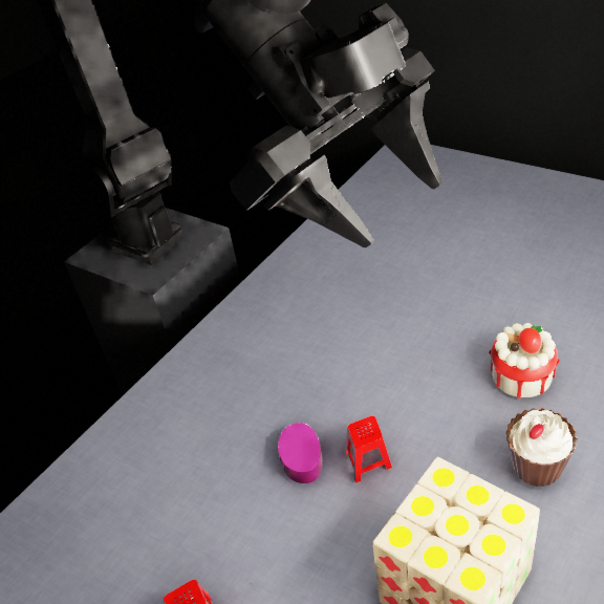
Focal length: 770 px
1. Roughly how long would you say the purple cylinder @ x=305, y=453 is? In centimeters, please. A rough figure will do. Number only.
6
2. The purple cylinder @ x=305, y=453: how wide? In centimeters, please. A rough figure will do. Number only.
4
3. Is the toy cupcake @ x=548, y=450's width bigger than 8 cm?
No
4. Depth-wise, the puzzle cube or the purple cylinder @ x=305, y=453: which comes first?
puzzle cube
